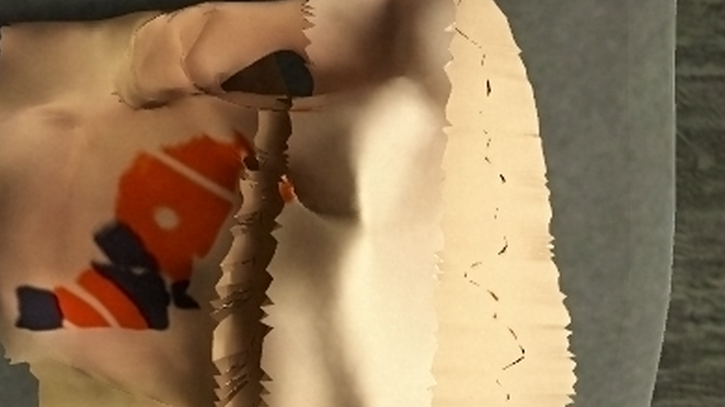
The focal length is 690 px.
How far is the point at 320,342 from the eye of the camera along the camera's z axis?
0.19m

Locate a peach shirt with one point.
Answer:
(378, 385)

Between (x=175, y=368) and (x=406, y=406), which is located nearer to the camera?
(x=406, y=406)

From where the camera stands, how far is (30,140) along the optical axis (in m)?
0.23

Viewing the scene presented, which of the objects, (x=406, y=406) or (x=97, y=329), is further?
(x=97, y=329)

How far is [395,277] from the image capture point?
0.684 feet

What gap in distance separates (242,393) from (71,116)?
111 mm

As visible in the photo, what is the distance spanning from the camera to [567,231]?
36.6 centimetres

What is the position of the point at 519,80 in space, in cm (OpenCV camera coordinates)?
(6.0, -4.7, 27.4)

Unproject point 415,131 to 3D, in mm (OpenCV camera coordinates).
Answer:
(16, -23, 222)

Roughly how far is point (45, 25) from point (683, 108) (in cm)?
89.0

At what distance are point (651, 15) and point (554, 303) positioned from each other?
0.16 metres

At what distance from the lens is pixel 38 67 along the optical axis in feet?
0.77

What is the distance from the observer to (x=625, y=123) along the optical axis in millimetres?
359

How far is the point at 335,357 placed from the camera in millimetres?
192

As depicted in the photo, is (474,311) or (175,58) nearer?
(175,58)

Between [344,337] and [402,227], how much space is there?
4.3 cm

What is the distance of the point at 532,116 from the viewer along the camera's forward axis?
277mm
